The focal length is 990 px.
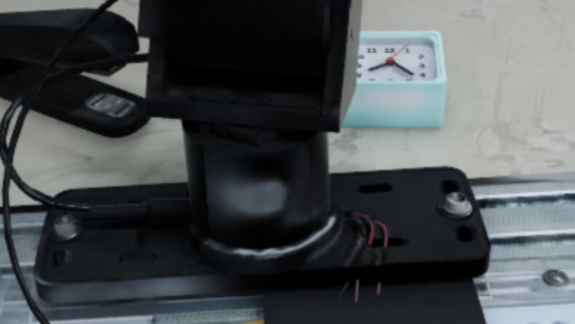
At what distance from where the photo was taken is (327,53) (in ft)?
1.31

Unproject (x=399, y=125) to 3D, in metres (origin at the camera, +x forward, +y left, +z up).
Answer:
(0.543, -0.061, 0.020)

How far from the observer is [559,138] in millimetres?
533

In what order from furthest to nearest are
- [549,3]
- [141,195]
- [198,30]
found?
[549,3] → [141,195] → [198,30]

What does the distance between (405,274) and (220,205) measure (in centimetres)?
8.6

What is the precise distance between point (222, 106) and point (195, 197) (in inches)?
1.87

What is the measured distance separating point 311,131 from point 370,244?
0.207 feet

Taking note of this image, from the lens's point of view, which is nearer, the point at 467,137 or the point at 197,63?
the point at 197,63

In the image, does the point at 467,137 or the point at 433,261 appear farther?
the point at 467,137

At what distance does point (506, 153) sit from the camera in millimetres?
523

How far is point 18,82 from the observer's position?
0.58 m

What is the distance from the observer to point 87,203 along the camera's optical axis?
1.551 ft

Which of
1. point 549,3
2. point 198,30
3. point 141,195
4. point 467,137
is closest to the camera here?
point 198,30

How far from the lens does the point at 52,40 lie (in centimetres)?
53.9

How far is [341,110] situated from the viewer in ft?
1.29

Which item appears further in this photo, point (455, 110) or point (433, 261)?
point (455, 110)

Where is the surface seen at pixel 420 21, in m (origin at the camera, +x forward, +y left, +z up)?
(0.648, -0.086, 0.092)

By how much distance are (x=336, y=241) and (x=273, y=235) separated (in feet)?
0.11

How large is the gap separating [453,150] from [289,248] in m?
0.14

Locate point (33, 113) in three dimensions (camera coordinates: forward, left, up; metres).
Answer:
(0.573, 0.148, 0.028)

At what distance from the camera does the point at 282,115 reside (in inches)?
15.68

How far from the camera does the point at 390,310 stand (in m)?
0.42

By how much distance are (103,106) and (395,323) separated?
228mm
